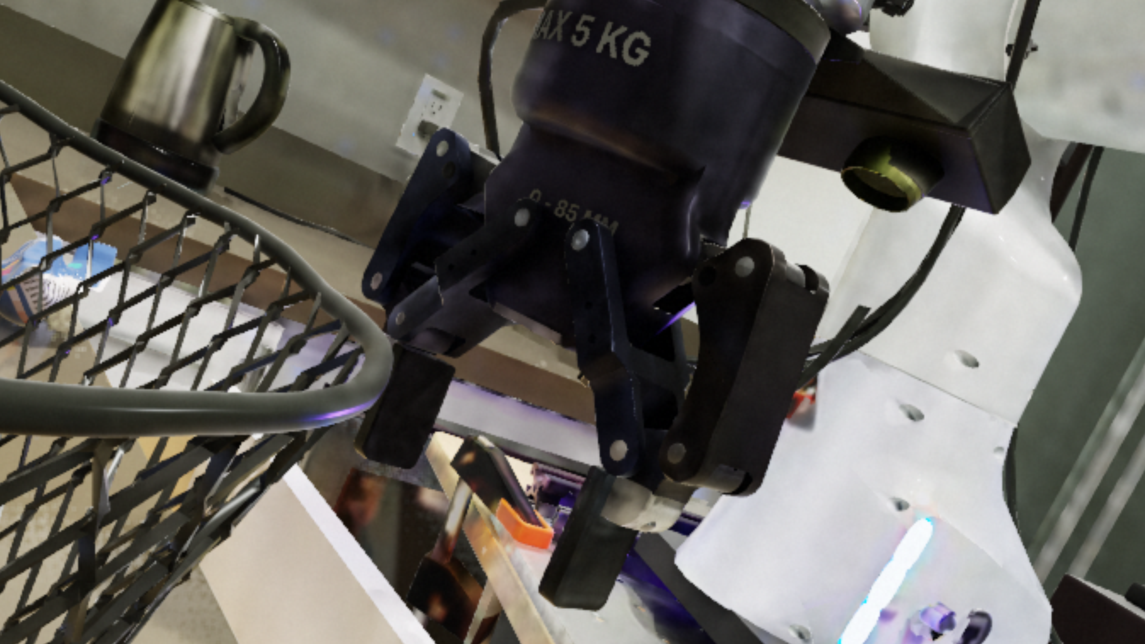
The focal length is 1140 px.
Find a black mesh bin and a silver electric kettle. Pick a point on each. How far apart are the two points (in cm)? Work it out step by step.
Black mesh bin: pixel (192, 410), depth: about 7.3 cm
Silver electric kettle: pixel (204, 50), depth: about 127.4 cm
Difference in the image plane: about 53.9 cm
Depth difference = 127.4 - 7.3 = 120.1 cm
Straight-line distance = sqrt(difference in the image plane^2 + depth difference^2) = sqrt(53.9^2 + 120.1^2) = 131.6 cm
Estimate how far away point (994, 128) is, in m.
0.318
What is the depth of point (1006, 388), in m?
0.546
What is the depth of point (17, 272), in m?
0.449
